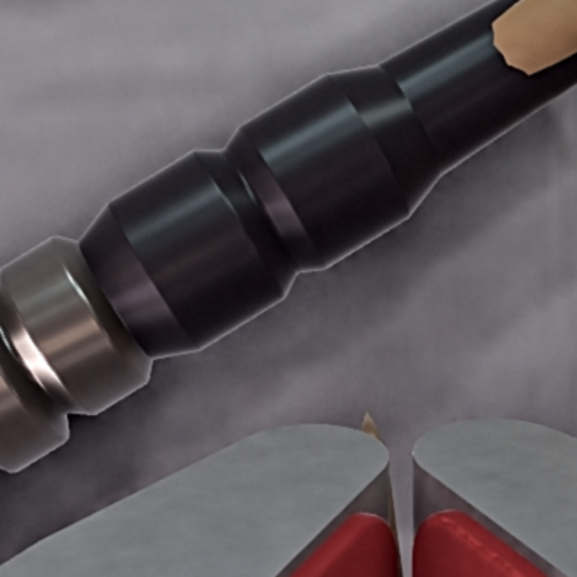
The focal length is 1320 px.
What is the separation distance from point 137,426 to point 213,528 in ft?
0.190

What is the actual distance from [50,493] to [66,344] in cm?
3.7

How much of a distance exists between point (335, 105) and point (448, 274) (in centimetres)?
3.6

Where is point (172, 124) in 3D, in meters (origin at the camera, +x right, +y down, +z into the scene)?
(-0.017, -0.024, 0.194)

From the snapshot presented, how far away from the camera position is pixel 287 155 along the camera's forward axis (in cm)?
16.7

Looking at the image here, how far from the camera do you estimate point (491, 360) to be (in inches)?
7.55

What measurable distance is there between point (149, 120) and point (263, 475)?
6.7cm

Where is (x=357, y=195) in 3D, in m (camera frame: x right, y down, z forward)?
(0.009, -0.012, 0.168)

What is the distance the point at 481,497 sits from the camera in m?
0.141

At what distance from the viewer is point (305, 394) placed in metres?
0.192

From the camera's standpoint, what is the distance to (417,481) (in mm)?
150

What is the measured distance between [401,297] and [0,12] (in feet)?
0.233

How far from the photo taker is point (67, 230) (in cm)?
19.4

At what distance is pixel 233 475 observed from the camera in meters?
0.148

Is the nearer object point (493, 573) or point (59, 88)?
point (493, 573)

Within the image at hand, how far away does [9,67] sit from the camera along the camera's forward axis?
0.195 m

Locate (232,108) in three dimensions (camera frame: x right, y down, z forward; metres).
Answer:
(-0.008, -0.026, 0.194)

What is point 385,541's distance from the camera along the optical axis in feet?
0.475

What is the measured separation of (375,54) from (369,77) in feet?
0.076
